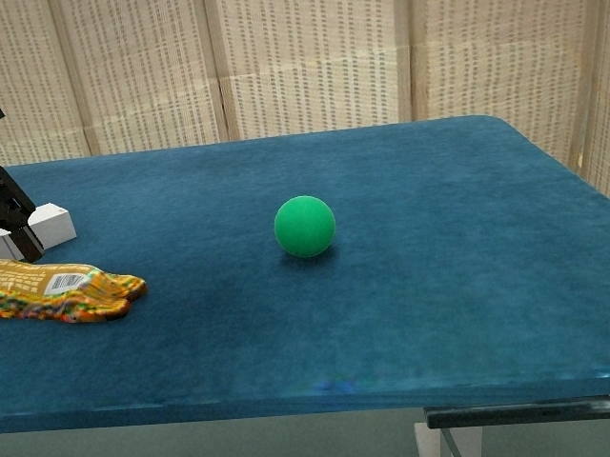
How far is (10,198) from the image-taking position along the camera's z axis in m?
0.559

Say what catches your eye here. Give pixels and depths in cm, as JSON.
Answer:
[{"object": "green ball", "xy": [299, 220], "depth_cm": 49.8}, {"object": "golden biscuit packet", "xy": [21, 281], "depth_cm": 49.5}]

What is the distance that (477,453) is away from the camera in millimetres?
821

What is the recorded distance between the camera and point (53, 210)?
652mm

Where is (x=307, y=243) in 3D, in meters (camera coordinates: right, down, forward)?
(0.002, 0.014, 0.502)

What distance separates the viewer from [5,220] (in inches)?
21.49

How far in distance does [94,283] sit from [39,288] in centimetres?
5.3

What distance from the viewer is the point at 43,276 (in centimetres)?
49.9

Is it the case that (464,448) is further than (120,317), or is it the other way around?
(464,448)

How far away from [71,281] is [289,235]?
209 millimetres

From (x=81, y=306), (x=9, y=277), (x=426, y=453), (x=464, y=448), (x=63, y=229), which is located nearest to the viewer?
(x=81, y=306)

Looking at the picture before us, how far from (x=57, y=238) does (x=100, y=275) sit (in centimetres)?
18.0

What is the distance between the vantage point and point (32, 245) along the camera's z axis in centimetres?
54.5

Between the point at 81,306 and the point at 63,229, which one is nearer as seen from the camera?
the point at 81,306

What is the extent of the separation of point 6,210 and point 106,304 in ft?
0.516

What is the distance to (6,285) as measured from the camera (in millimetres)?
494

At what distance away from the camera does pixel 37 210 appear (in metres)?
0.660

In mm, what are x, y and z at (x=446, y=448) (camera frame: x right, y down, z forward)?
(235, 366, 853)
